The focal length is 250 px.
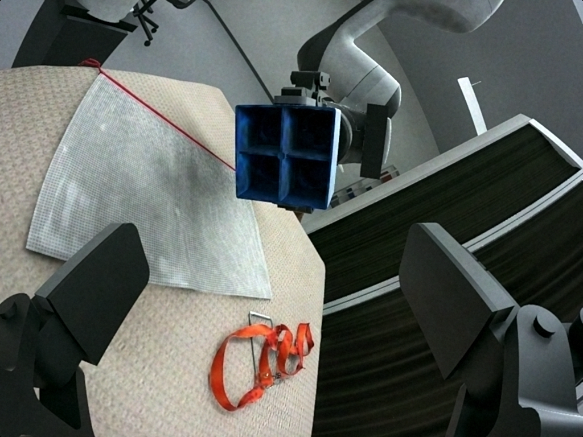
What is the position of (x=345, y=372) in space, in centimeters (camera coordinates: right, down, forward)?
(11.2, 31.7, 44.1)

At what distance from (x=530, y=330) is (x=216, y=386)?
25.6 centimetres

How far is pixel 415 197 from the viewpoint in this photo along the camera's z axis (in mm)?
781

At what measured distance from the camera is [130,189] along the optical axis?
0.731ft

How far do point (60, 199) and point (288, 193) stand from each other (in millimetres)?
189

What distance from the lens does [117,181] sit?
0.685ft

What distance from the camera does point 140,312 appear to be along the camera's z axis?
182 mm

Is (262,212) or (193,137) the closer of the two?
(193,137)

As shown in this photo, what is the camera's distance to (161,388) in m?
0.160

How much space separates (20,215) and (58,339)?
0.173m

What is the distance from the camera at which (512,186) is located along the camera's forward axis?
610 millimetres

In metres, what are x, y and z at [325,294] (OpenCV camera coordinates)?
(0.111, 0.248, 0.788)

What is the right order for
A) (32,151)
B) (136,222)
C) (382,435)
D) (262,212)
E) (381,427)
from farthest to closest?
1. (262,212)
2. (381,427)
3. (382,435)
4. (136,222)
5. (32,151)

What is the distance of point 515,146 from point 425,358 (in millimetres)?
828

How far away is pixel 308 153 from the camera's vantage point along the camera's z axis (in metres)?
0.156

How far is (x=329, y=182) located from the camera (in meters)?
0.148

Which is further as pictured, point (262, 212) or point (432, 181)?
point (432, 181)

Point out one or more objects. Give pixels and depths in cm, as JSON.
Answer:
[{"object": "light grey rectangular sheet", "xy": [180, 220], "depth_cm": 27.8}, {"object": "blue box", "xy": [295, 175], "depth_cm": 18.9}, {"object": "orange lanyard", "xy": [267, 377], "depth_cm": 26.4}]
